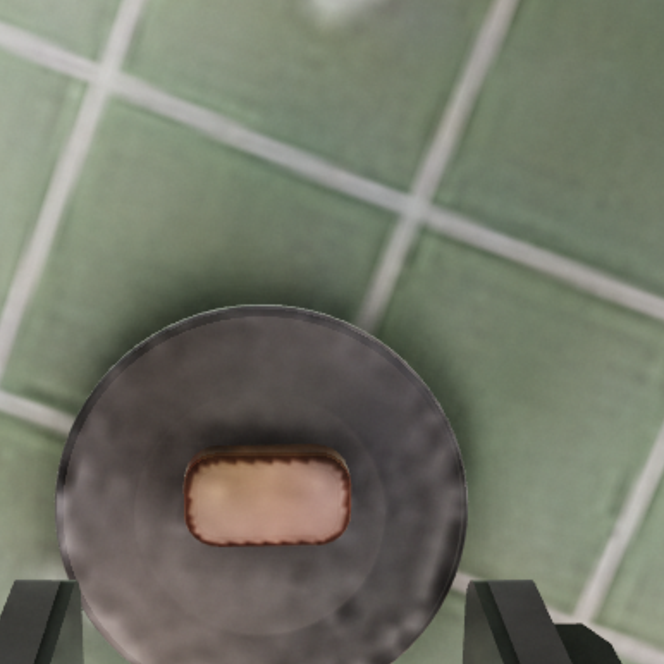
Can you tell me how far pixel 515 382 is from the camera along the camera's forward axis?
0.24 meters

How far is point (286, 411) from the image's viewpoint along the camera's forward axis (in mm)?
221

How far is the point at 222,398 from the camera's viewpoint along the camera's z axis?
220 mm

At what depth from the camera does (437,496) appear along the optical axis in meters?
0.22

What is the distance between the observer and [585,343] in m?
0.24

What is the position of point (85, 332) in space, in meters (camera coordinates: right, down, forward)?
(-0.037, 0.000, 0.233)

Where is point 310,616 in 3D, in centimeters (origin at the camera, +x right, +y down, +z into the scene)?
(-0.3, 4.1, 22.5)

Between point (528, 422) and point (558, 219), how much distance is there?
1.21 inches

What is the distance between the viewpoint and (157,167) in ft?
0.76

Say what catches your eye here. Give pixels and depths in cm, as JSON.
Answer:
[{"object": "teapot lid", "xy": [183, 539], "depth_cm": 22.2}]

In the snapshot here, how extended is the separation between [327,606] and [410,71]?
0.08m

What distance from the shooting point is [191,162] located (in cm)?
23.1

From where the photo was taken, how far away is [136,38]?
0.23m
